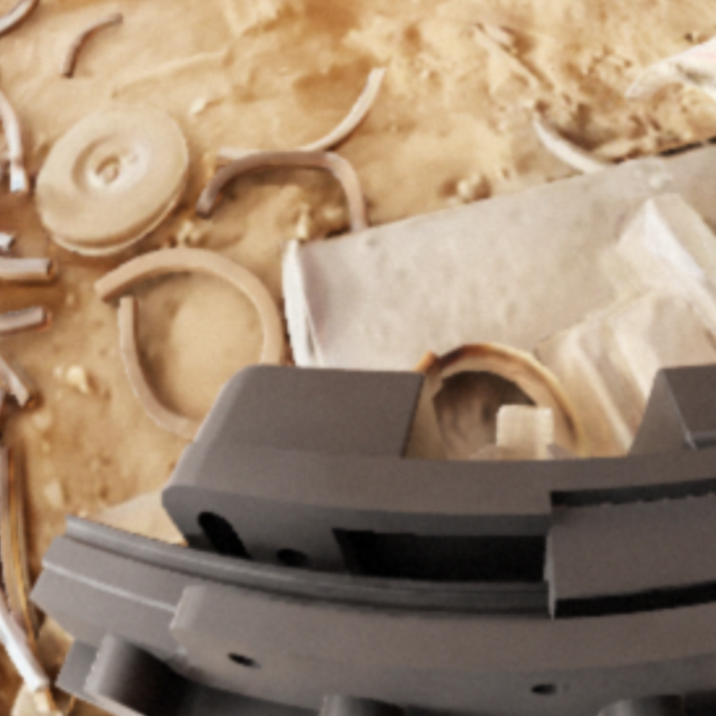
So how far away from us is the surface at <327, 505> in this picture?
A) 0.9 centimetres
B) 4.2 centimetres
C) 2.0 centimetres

B

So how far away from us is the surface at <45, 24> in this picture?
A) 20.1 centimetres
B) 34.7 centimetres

B

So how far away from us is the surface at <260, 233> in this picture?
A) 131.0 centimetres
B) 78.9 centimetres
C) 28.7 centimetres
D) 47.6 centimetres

C

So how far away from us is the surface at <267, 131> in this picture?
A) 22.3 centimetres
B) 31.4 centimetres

B

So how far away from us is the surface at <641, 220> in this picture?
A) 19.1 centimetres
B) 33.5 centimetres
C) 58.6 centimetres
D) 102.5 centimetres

A

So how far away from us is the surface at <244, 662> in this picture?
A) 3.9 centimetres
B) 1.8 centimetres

A

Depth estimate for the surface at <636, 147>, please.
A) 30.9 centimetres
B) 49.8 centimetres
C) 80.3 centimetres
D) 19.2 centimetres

A

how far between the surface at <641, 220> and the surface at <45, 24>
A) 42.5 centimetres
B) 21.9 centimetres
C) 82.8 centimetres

A

